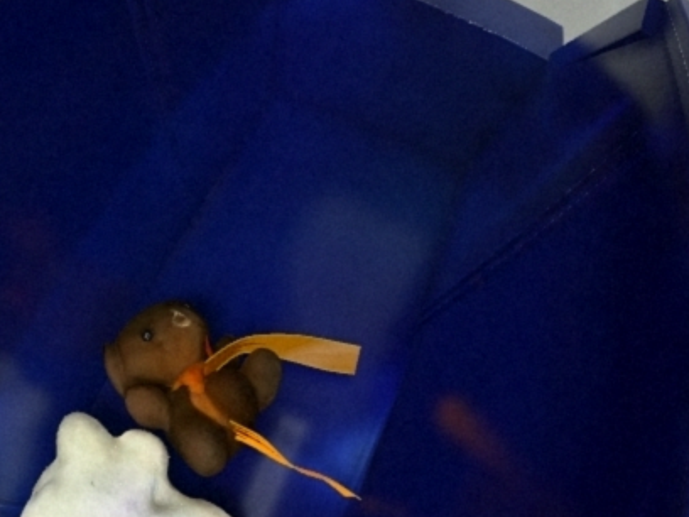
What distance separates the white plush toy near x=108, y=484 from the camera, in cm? 11.8 cm
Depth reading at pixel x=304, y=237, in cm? 19.7 cm
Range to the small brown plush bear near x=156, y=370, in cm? 13.7 cm
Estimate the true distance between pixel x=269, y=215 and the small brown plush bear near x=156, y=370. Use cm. 8.2 cm
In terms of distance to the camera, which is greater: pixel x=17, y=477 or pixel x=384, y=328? pixel x=384, y=328
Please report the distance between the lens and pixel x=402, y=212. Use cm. 21.2 cm
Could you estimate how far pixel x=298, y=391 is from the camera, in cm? 16.8 cm
